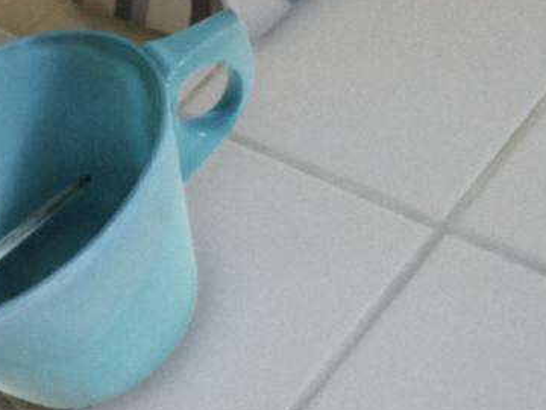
### Which of point (433,392) and point (431,44) is the camera farther from?
point (431,44)

### Tell me how far it is between point (273,120) and point (67,172). In centimetres, please.
7.1 cm

### In this picture, how far from the camera is point (401,34), in centimetres?
26.4 cm

### how far away is point (431,44) from point (401,34)
In centimetres, please.
1.3 cm

### Determine whether point (129,132) or point (273,120) is closer to the camera.
point (129,132)

### I need to know if point (67,172) is closer than 10 cm to the camera. (yes/no)
no

### Let me check the distance from point (433,392) to point (20,343). In centimetres, please.
9.5 cm

